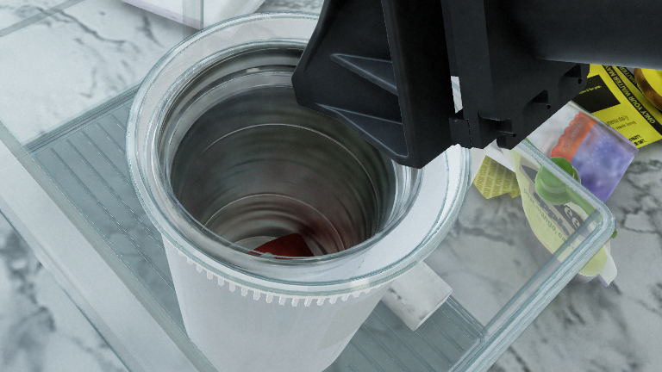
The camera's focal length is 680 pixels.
1. Using depth, how far is the spot at pixel (642,1) from the spot at pixel (214,194)?
(A) 20.6 cm (B) 5.3 cm (C) 8.3 cm (D) 13.1 cm
A
2. What's the depth of the spot at pixel (354,38) in this frame?
(A) 13.2 cm (B) 22.1 cm
B
3. Given the spot at pixel (417,284) and the spot at pixel (480,9), return the one farther from the camera.
(A) the spot at pixel (480,9) (B) the spot at pixel (417,284)
B
